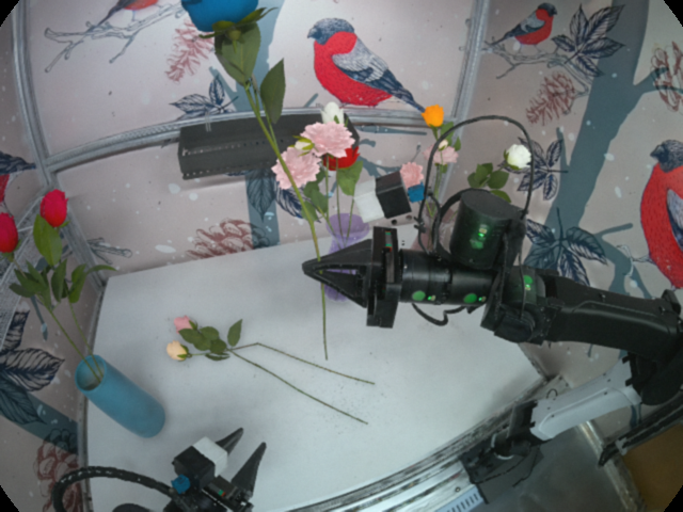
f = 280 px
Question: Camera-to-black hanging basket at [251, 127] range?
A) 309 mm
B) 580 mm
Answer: B

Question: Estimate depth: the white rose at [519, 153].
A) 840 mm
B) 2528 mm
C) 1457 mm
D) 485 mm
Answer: D

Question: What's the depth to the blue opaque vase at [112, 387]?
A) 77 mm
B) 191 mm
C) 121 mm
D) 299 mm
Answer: D

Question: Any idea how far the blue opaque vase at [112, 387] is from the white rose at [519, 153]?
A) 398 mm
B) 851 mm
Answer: B

